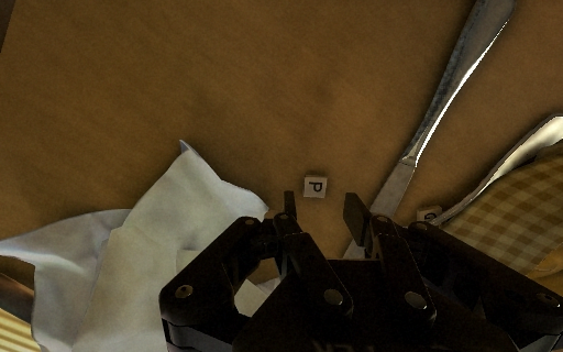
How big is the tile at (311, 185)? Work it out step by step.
True size ≈ 1.9 cm
Edges: (303, 185), (326, 187)
Size in pixels = √((326 - 303)² + (187 - 185)²) = 23 px
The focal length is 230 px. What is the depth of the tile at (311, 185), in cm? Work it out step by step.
Distance = focal length · true size / size in pixels = 230 · 1.9 / 23 = 19.0 cm
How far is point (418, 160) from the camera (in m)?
0.19
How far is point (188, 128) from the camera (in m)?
0.18
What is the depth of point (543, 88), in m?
0.17
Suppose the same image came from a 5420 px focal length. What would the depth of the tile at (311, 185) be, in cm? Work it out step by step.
Distance = focal length · true size / size in pixels = 5420 · 1.9 / 23 = 447.7 cm
